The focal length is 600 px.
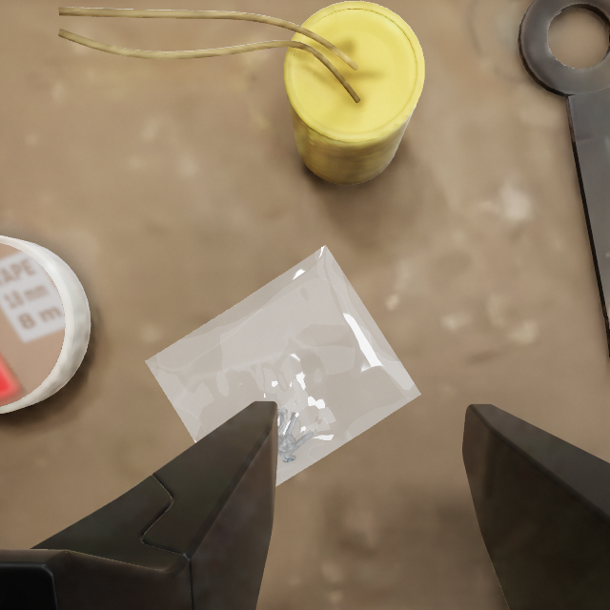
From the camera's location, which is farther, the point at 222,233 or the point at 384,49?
the point at 222,233

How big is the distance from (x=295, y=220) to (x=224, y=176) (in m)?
0.029

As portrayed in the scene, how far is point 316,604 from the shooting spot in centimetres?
20.7

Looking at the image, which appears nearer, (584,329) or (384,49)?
(384,49)

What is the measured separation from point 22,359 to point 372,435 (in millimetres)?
118

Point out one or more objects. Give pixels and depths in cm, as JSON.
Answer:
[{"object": "yellow capacitor", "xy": [366, 107], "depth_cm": 15.3}, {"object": "clear plastic packet", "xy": [267, 353], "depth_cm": 20.4}]

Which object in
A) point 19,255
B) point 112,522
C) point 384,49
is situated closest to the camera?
point 112,522

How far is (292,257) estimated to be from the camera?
0.682 ft

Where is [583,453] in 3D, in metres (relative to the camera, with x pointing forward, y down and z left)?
(0.080, 0.020, -0.037)

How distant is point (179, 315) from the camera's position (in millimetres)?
209

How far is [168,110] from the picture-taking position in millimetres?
210

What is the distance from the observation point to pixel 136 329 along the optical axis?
0.689ft

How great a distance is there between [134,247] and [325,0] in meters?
0.108

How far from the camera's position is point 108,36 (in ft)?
0.692

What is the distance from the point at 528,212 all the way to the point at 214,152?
0.358ft

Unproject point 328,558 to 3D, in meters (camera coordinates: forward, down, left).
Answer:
(0.207, 0.087, -0.008)

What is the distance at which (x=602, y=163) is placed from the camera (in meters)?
0.200

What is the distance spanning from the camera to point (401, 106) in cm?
15.2
